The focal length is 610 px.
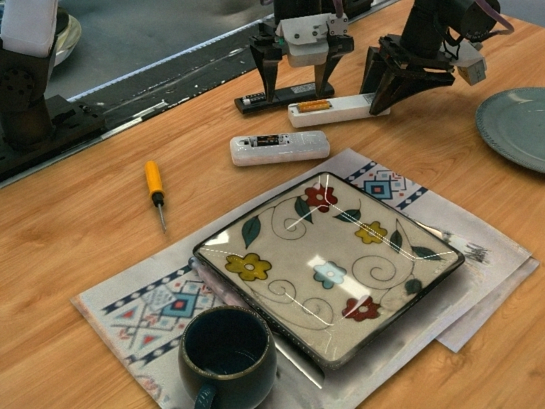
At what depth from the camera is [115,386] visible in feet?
1.835

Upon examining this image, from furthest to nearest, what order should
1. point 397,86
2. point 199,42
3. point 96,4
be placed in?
point 96,4 → point 199,42 → point 397,86

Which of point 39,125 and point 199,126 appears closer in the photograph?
point 39,125

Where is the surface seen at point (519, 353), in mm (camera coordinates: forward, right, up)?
(581, 236, -142)

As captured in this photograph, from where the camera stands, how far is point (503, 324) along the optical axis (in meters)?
0.608

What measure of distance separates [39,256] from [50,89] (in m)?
0.378

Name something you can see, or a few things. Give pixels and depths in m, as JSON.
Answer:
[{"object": "cream square plate", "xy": [348, 290], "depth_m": 0.628}, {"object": "dark blue mug", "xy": [233, 339], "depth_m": 0.579}, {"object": "black remote control", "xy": [288, 91], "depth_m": 0.930}, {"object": "yellow screwdriver", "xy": [159, 193], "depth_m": 0.746}, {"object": "white remote control", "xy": [306, 143], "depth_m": 0.814}]

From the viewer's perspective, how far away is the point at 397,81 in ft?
2.817

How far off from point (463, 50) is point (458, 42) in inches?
4.32

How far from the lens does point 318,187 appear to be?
746 mm

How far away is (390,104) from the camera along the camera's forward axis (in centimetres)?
88.5

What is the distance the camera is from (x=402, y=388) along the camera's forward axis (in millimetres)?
554

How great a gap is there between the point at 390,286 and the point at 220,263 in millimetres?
179

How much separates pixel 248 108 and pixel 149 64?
23.2cm

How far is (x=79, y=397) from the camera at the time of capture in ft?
1.809

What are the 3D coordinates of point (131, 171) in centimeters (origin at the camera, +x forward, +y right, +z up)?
(80.8, -18.6, 4.4)

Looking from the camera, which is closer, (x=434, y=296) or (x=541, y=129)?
(x=434, y=296)

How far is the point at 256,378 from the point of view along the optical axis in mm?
501
